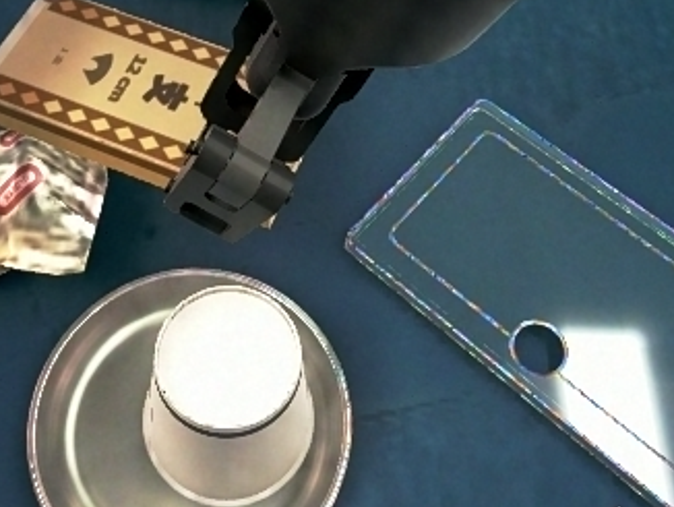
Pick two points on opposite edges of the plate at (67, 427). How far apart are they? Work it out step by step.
True size ~ 13.6 cm
Edge pixels: (26, 433), (351, 433)
Apparent size = 351 - 26 = 325 px
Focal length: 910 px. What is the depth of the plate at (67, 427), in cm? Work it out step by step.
Depth = focal length * true size / apparent size = 910 * 13.6 / 325 = 38.1 cm
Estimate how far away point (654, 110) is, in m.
0.508
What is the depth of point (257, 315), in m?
0.343
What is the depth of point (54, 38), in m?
0.344
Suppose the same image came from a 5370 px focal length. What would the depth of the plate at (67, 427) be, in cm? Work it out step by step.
Depth = focal length * true size / apparent size = 5370 * 13.6 / 325 = 224.7 cm
